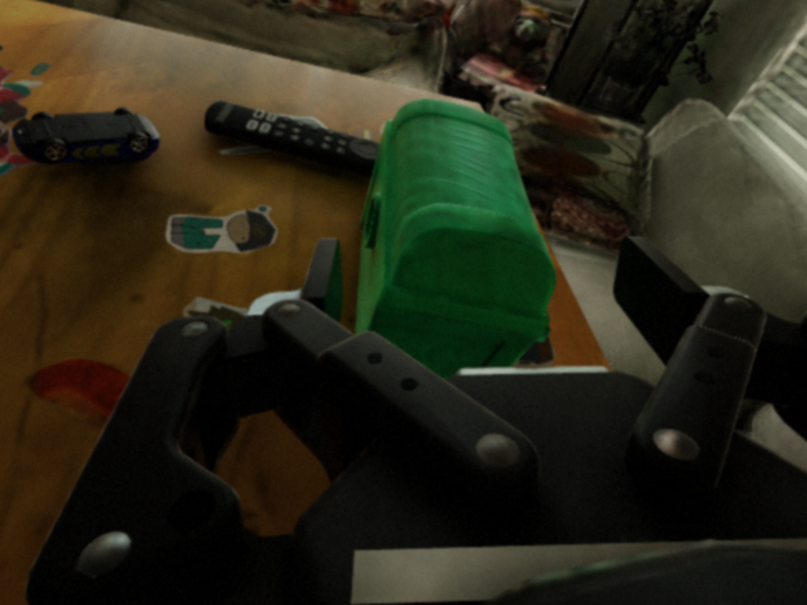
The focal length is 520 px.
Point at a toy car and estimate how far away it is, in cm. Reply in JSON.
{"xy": [139, 132], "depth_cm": 30.5}
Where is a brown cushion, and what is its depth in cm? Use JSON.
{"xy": [488, 15], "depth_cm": 171.0}
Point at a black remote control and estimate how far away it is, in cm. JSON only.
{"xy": [250, 125], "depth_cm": 36.3}
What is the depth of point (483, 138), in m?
0.27
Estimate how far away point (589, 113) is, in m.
1.49
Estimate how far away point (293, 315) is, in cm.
11.0
